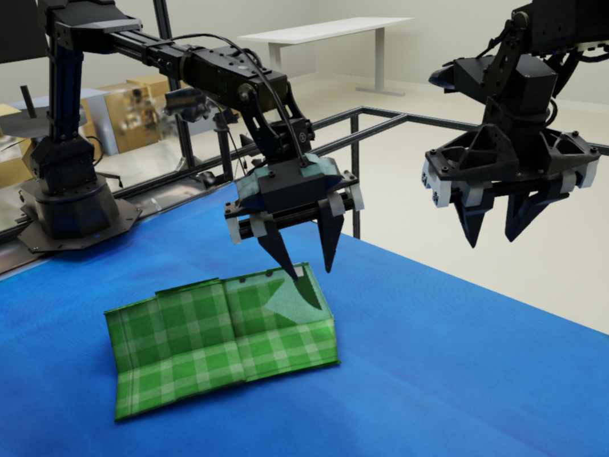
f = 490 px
what's the real distance point (x=531, y=149) to the green cloth at (x=160, y=352)
In cm, please. No need to be exact.
Answer:
48 cm.
Can you estimate how far point (x=507, y=144) is from point (x=168, y=62)? In cm, please. No need to be exact.
Answer:
37 cm.
which one closer to camera, point (x=140, y=315) or point (x=531, y=149)?
Answer:
Point (x=531, y=149).
Farther one, point (x=125, y=379) or point (x=507, y=144)?
Answer:
Point (x=125, y=379).
By how much does the camera's distance to point (x=114, y=28) exceed its distance to point (x=531, y=135)? In cm, please. No need to be exact.
Answer:
19 cm.
What is the distance between point (x=140, y=315) and point (x=531, y=135), measured point to point? In cm, please. No need to be exact.
Answer:
49 cm.
